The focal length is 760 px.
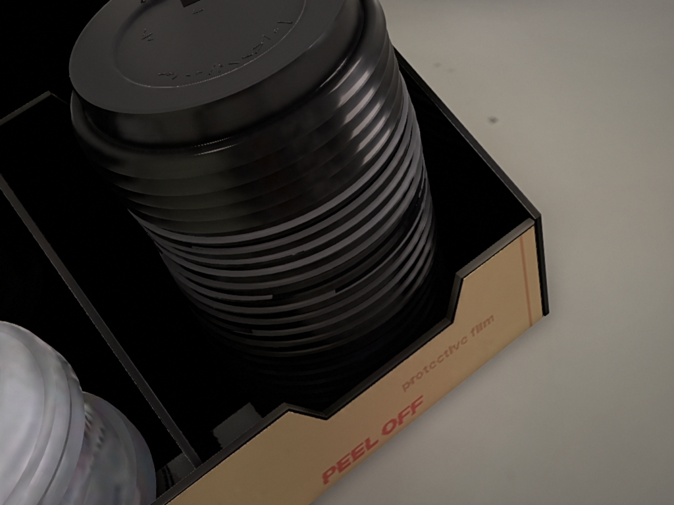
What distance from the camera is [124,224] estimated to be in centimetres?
29.6

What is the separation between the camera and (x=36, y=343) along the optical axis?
236 millimetres

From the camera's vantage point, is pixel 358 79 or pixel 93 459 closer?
pixel 358 79

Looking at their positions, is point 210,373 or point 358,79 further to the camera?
point 210,373

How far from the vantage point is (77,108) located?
20.5 cm

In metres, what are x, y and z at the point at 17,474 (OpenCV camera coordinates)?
(-0.086, 0.060, 0.205)

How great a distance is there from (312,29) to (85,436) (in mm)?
147

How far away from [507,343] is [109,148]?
15.1cm

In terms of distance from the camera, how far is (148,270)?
31.5cm

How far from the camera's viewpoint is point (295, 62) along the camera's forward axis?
17.7 centimetres

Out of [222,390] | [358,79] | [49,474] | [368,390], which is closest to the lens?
[358,79]

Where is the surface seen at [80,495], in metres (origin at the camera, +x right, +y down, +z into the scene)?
(-0.078, 0.074, 0.230)

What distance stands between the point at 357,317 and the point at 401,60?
84mm

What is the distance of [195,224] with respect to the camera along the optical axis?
7.86 inches

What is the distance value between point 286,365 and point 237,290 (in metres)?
0.036

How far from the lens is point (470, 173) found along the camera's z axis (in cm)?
25.1

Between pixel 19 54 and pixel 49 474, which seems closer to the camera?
pixel 49 474

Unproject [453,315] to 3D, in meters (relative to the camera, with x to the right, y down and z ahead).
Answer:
(0.036, 0.020, 0.236)

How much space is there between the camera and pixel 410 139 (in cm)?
22.4

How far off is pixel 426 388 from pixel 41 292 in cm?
15.1

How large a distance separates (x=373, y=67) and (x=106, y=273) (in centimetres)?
16.2

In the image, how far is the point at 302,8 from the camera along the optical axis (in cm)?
19.2

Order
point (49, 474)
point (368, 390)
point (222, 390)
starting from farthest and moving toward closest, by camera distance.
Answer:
point (222, 390), point (368, 390), point (49, 474)
